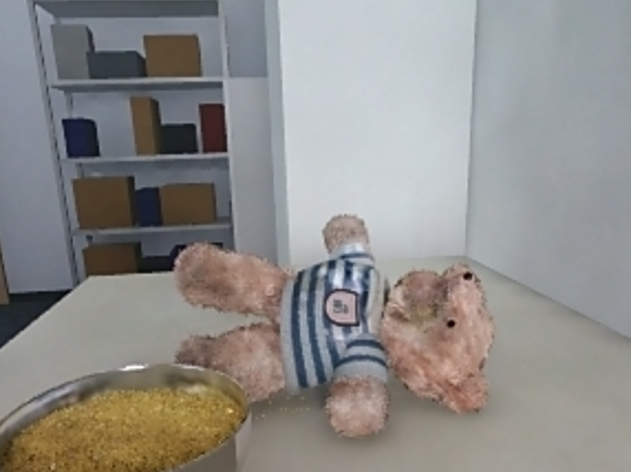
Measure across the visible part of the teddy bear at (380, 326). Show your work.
True size ~ 21.3 cm
Edges: (236, 326), (494, 326)
Size in pixels = 494 - 236 = 258 px
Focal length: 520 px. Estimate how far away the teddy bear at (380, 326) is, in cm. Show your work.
Distance = focal length * true size / size in pixels = 520 * 21.3 / 258 = 42.9 cm
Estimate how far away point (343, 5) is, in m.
0.878
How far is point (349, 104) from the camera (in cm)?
92.1
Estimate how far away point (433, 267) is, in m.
0.921
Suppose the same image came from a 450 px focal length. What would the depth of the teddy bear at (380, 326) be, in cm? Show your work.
Distance = focal length * true size / size in pixels = 450 * 21.3 / 258 = 37.2 cm
